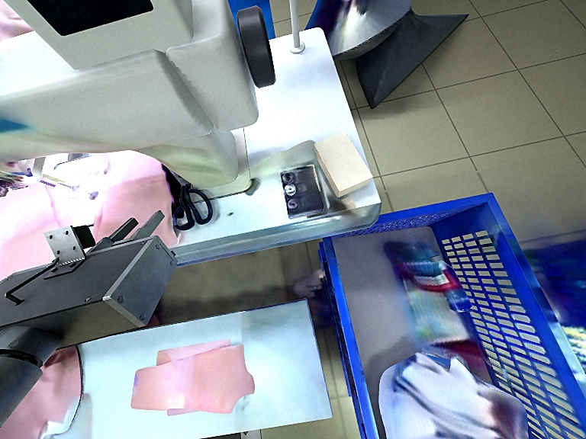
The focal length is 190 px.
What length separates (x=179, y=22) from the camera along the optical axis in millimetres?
175

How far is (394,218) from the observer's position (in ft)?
1.551

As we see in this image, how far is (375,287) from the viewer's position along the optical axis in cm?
53.8

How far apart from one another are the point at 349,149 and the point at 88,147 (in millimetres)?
401

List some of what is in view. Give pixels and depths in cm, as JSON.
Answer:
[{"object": "hand wheel", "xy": [261, 68], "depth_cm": 22.8}, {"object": "blue basket", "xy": [450, 220], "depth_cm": 59.0}, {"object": "small beige box", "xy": [341, 176], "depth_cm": 34.2}, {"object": "pink panel", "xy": [184, 379], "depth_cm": 58.9}, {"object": "bobbin tray", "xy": [313, 204], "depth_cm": 36.2}]

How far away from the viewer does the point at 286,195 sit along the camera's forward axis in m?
0.374

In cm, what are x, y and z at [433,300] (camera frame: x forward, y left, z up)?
(57.5, -42.5, -24.5)

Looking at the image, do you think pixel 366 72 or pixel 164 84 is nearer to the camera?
pixel 164 84

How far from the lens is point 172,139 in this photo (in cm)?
27.6

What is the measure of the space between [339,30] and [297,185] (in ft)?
3.015

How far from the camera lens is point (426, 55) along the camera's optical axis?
125.5 cm

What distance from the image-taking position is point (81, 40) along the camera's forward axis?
6.89 inches

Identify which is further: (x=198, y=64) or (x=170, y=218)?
(x=170, y=218)

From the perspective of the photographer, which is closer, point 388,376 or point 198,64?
point 198,64

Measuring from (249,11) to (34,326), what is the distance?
349 mm

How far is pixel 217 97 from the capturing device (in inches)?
9.35

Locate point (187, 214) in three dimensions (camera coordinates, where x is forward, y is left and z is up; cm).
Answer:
(37.7, 20.9, 1.0)

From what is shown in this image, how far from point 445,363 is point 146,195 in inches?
33.85
